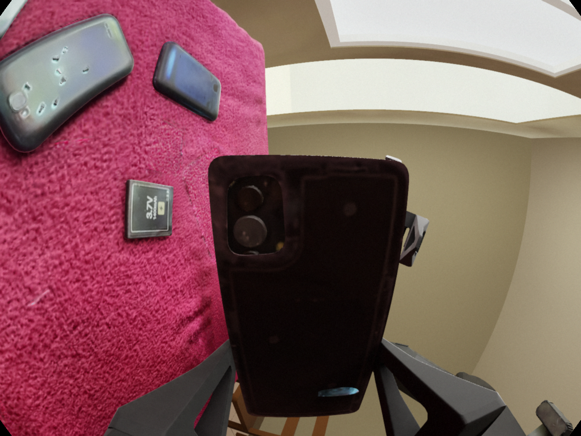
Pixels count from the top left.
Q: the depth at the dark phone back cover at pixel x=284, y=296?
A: The dark phone back cover at pixel x=284, y=296 sits about 9.6 cm away.
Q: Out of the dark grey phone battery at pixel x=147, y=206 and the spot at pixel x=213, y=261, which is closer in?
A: Going with the dark grey phone battery at pixel x=147, y=206.
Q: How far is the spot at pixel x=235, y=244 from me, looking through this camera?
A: Roughly 9.3 cm.
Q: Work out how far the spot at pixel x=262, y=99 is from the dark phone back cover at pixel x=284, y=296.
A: Just about 41.3 cm.
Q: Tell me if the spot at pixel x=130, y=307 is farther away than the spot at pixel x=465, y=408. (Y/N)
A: Y
